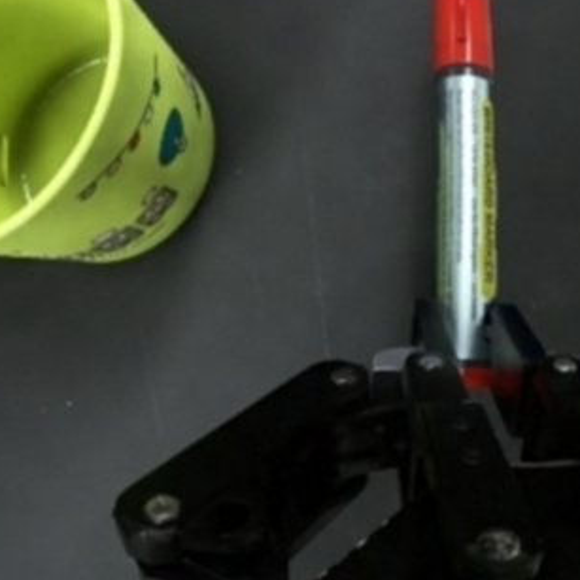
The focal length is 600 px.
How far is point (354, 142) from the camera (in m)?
0.208
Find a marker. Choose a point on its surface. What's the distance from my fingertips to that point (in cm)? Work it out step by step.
Where the fingertips would meet: at (460, 334), depth ≈ 16.9 cm
Marker: at (454, 112), depth ≈ 16.1 cm
Ahead = object depth − fingertip depth = 16.1 − 16.9 = -0.8 cm
Right of the fingertips ≈ -0.2 cm
Down from the fingertips ≈ -6.3 cm
Distance = √(ahead² + right² + down²) = √((-0.8)² + (-0.2)² + (-6.3)²) = 6.4 cm
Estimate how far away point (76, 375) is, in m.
0.214
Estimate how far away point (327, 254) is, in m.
0.212
